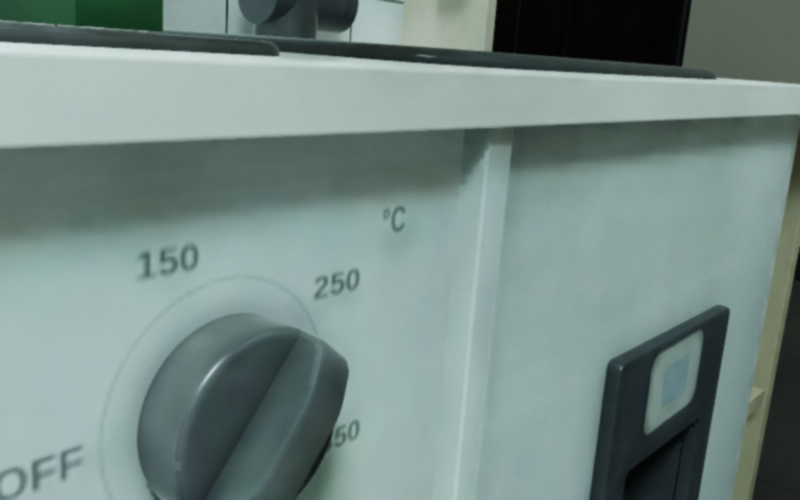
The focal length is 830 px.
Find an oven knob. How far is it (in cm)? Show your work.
Position in the image: (201, 405)
Endpoints: (150, 386), (328, 445)
Size in pixels = sqrt((328 - 150)^2 + (445 - 386)^2) = 188 px
Actual size ≈ 3.3 cm
Distance = focal length * actual size / size in pixels = 830 * 3.3 / 188 = 14.6 cm
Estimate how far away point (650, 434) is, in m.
0.324
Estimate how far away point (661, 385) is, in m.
0.323
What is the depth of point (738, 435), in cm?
44.7
